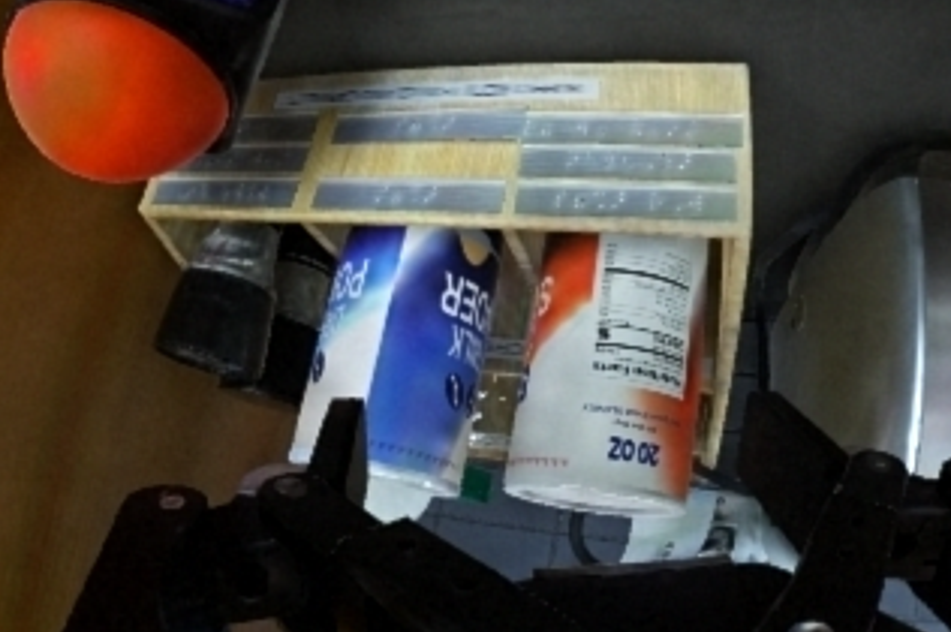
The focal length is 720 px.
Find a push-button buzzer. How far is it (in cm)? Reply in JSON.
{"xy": [148, 58], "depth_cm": 20.7}
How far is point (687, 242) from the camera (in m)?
0.29
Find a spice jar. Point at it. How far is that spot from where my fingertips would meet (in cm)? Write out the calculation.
Where the fingertips would meet: at (551, 415), depth ≈ 16.6 cm
Spice jar: at (224, 296), depth ≈ 33.7 cm
Ahead = object depth − fingertip depth = 33.7 − 16.6 = 17.1 cm
Right of the fingertips ≈ -13.2 cm
Down from the fingertips ≈ -2.0 cm
Total distance = √(ahead² + right² + down²) = √(17.1² + (-13.2)² + (-2.0)²) = 21.7 cm
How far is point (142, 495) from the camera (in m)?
0.10
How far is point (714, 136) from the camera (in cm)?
27.4
